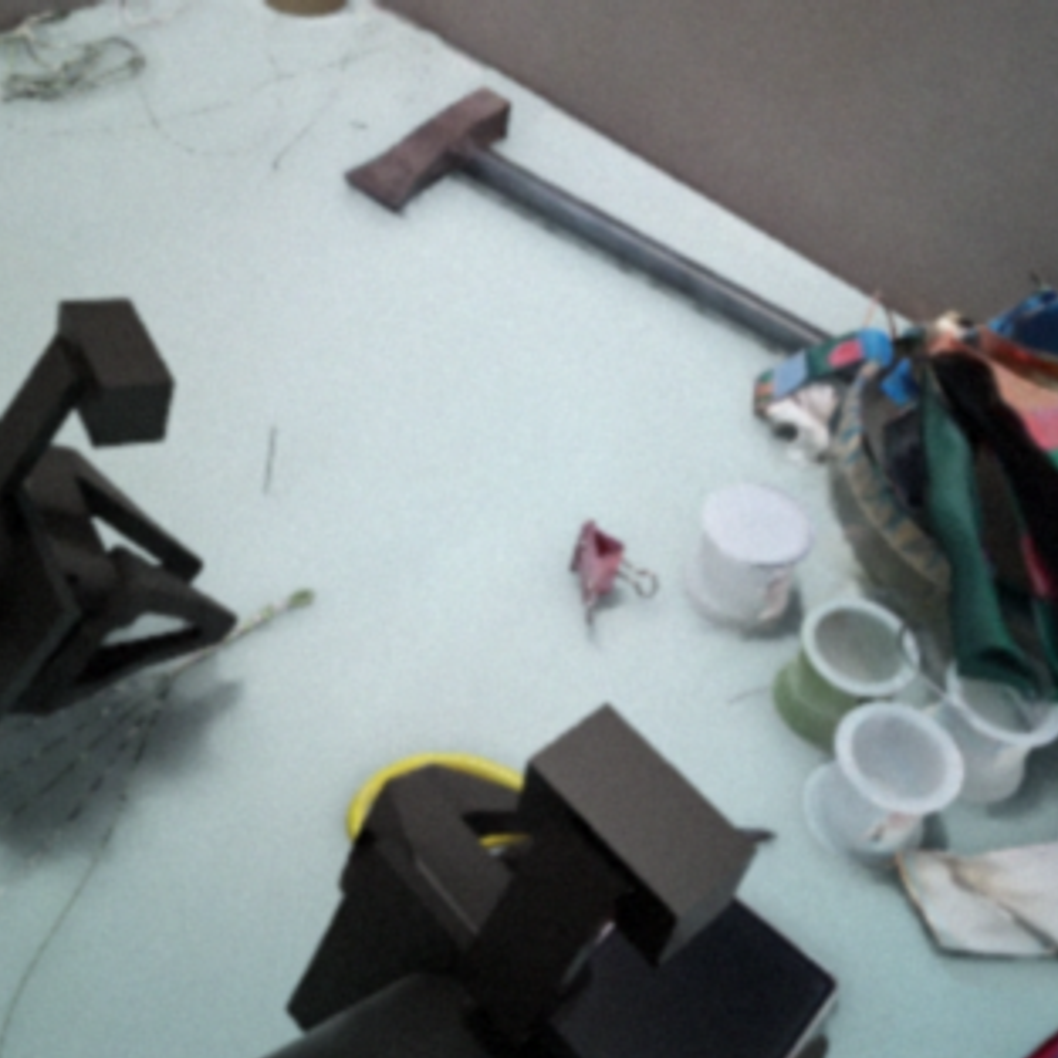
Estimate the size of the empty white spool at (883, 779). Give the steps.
Real span: about 6.5 cm
Opposite edges: (830, 851), (929, 717)
Span in the image = sqrt((929 - 830)^2 + (851 - 717)^2) = 167 px
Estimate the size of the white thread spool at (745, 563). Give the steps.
Real span: about 6.5 cm
Opposite edges: (724, 628), (771, 486)
Span in the image = sqrt((771 - 724)^2 + (628 - 486)^2) = 150 px
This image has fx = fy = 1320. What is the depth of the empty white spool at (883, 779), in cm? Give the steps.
Depth = focal length * real span / span in the image = 1320 * 6.5 / 167 = 51.4 cm
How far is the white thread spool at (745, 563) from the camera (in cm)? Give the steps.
Depth = focal length * real span / span in the image = 1320 * 6.5 / 150 = 57.2 cm
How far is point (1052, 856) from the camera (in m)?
0.517
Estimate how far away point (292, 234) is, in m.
0.724
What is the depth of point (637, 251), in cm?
72.9
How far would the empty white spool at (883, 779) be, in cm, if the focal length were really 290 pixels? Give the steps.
Depth = focal length * real span / span in the image = 290 * 6.5 / 167 = 11.3 cm
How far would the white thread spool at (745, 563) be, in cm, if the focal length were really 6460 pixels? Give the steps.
Depth = focal length * real span / span in the image = 6460 * 6.5 / 150 = 279.9 cm
